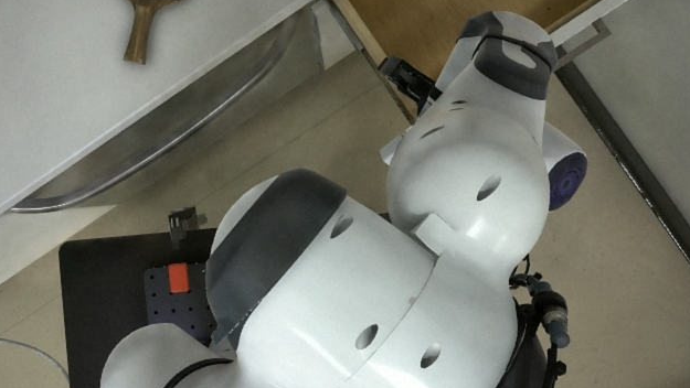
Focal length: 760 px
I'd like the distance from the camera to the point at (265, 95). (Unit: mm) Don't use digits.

one thousand six hundred ninety-two millimetres

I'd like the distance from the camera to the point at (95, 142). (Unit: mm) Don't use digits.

one thousand one hundred millimetres

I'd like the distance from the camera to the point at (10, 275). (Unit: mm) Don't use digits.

one thousand eight hundred twenty-four millimetres

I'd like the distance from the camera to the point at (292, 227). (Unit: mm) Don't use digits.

four hundred ten millimetres

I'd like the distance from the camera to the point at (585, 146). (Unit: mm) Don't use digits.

one thousand nine hundred fifty-six millimetres

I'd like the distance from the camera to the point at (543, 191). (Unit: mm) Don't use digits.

four hundred seventy-one millimetres

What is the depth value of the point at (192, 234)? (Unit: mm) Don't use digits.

one thousand seventy-one millimetres

